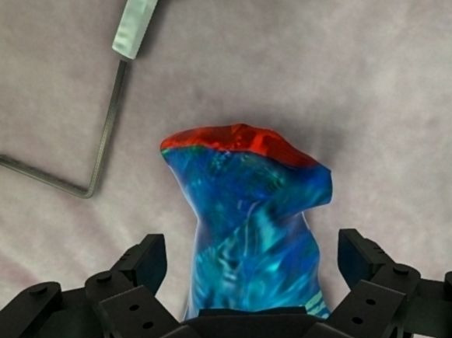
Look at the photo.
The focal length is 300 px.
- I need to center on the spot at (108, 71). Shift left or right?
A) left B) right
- A)
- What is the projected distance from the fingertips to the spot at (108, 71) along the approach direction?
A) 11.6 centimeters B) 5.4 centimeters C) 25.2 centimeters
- B)
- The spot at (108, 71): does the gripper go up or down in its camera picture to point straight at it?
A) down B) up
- B)
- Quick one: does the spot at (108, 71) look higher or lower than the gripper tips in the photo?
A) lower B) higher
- B)
